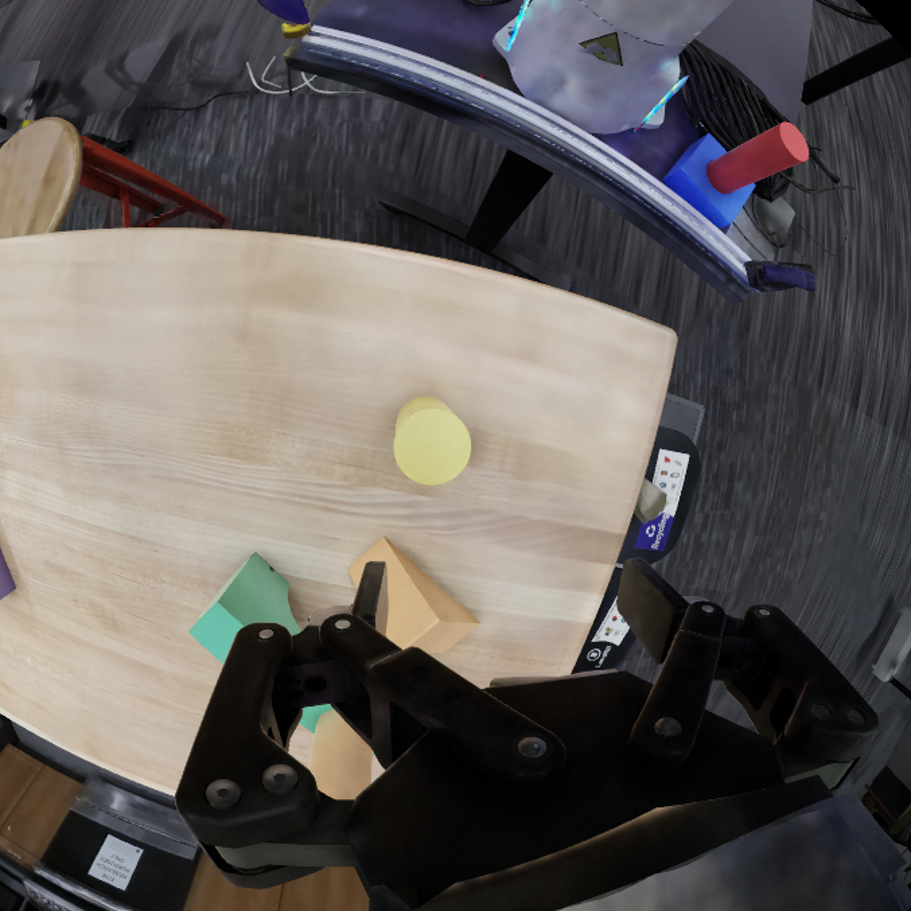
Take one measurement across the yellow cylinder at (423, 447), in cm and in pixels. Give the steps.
Physical size ~ 3.8 cm
Endpoints: (401, 470), (456, 415)
Size in the image = sqrt((456 - 401)**2 + (470 - 415)**2) = 78 px
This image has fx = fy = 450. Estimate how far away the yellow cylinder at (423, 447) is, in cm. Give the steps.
Distance = focal length * physical size / size in the image = 450 * 3.8 / 78 = 21.9 cm
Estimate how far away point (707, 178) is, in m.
0.302
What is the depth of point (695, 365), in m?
1.239
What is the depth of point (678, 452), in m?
0.782
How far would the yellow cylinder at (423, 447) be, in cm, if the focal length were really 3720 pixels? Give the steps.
Distance = focal length * physical size / size in the image = 3720 * 3.8 / 78 = 181.2 cm
